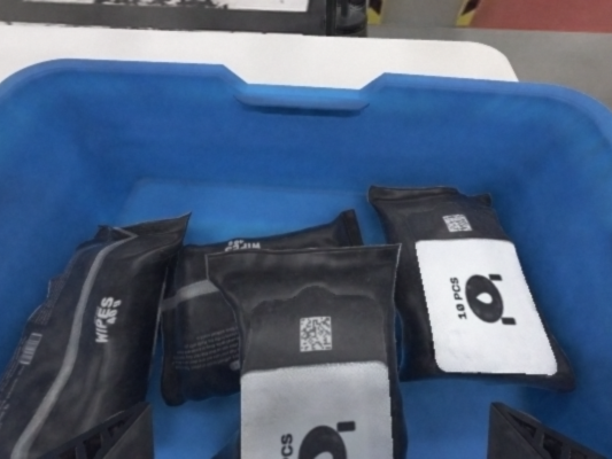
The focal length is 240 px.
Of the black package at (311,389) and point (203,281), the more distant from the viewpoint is point (203,281).
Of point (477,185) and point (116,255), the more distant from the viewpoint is point (477,185).
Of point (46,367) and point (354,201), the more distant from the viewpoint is point (354,201).
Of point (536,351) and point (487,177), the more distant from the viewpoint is point (487,177).
